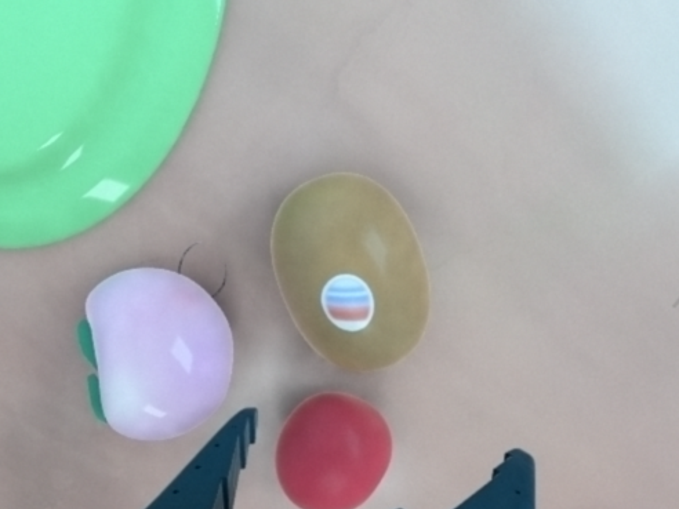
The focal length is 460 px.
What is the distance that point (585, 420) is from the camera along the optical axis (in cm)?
24.1

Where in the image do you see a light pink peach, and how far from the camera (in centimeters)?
(169,348), 15.9 centimeters

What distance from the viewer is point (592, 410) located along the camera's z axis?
0.240m

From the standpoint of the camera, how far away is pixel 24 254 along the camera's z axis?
0.193 meters

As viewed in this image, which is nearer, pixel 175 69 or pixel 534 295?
pixel 175 69

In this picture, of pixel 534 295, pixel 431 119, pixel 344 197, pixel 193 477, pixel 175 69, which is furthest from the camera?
pixel 534 295

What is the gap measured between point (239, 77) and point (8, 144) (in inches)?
3.61

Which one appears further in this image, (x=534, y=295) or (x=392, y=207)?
(x=534, y=295)

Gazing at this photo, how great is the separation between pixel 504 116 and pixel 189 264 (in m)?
0.151

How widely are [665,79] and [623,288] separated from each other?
94 millimetres

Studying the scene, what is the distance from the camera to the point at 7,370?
203 mm

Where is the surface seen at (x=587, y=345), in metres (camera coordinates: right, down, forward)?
(0.119, 0.044, 0.232)

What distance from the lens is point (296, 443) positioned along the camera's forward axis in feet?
0.605

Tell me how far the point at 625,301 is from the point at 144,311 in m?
0.216

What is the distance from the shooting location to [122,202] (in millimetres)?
190

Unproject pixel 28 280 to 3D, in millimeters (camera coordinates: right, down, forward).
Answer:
(-137, 11, 195)

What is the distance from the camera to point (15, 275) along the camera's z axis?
19.4 centimetres

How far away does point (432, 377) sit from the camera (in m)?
0.227

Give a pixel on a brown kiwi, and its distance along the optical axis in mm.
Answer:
[349, 236], 151 mm

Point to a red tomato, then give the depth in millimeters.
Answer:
(329, 462), 178 millimeters
